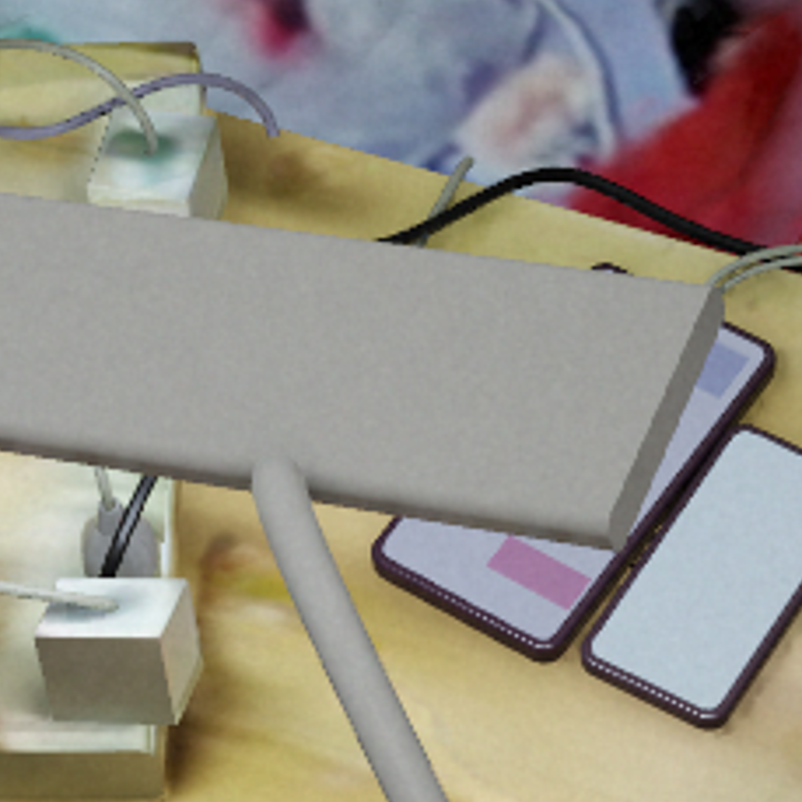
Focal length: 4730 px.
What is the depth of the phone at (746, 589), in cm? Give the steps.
Real span: about 5.9 cm
Edge pixels: (658, 530), (794, 621)
Span in pixels = sqrt((794 - 658)^2 + (621 - 530)^2) = 164 px
Distance from the camera = focal length * real span / span in pixels = 4730 * 5.9 / 164 = 170.2 cm
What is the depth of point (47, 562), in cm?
164.3
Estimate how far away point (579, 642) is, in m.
1.64
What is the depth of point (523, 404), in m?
1.21
